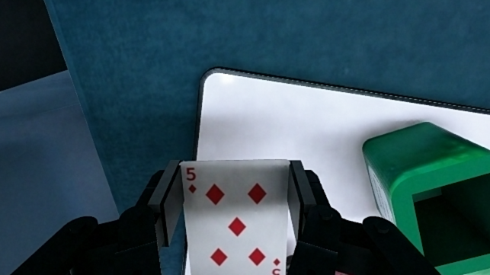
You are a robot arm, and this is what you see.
> How far should you strafe to line up with the green tub located at <464, 193>, in cm?
right: 15.5
> quick one: wrist camera frame, up or down for the fingers to point at the green tub located at <464, 193>
down
> Approach-axis distance from fingertips to the green tub located at <464, 193>, please. Use cm. Digits only.
3.3
